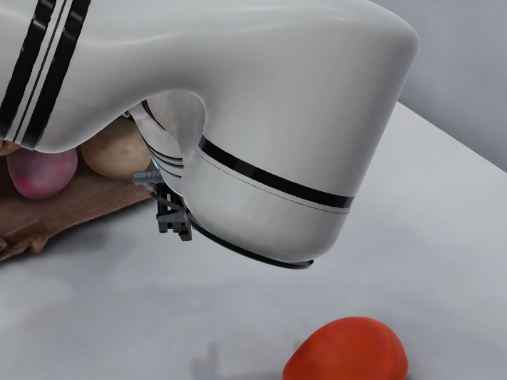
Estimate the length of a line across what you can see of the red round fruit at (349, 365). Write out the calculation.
Real span ≈ 9.1 cm
Opposite edges: (286, 363), (408, 368)
Apparent span = sqrt((408 - 286)^2 + (368 - 363)^2) = 122 px
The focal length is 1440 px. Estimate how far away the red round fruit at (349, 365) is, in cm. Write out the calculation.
Distance from the camera = focal length * real span / apparent span = 1440 * 9.1 / 122 = 107.4 cm
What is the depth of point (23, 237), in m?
1.264
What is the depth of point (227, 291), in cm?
120.1
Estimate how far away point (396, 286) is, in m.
1.189
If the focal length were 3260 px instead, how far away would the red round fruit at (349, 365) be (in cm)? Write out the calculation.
Distance from the camera = focal length * real span / apparent span = 3260 * 9.1 / 122 = 243.2 cm
